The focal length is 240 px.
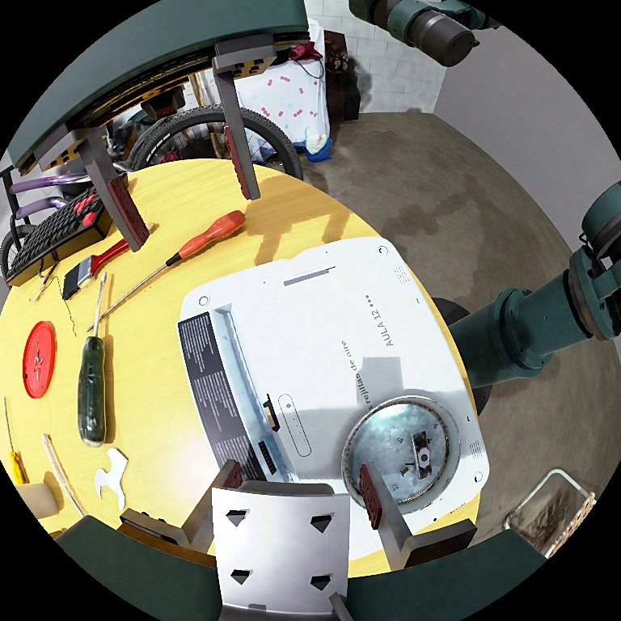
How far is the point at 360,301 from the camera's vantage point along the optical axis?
183 millimetres

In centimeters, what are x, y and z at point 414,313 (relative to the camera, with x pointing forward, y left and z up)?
(17.9, -8.4, -0.2)

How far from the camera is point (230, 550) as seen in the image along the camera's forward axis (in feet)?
0.092

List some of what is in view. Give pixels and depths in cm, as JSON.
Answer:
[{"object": "bicycle", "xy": [76, 179], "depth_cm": 48.7}, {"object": "black keyboard", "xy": [74, 229], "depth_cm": 21.0}, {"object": "silver wrench", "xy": [108, 479], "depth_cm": 13.8}, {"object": "red round lid", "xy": [43, 334], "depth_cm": 19.3}, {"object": "green handled screwdriver", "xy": [93, 365], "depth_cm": 16.4}, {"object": "red handled screwdriver", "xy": [225, 228], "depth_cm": 22.2}]

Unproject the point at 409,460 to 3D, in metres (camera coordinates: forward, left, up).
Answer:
(0.137, -0.071, -0.108)

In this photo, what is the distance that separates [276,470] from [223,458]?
0.039 m

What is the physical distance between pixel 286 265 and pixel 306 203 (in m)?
0.110

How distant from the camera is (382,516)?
0.237 ft

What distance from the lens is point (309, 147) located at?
1.232m

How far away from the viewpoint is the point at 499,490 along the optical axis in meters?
0.665

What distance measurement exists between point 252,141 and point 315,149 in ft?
1.337

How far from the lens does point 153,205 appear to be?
0.269 m

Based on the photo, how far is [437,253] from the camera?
113.4 centimetres

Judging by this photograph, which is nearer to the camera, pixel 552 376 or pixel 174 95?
pixel 174 95

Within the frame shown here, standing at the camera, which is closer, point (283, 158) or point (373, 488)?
point (373, 488)

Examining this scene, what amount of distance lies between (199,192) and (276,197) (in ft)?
0.372

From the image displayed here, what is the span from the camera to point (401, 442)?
0.139 metres

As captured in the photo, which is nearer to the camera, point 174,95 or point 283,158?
point 174,95
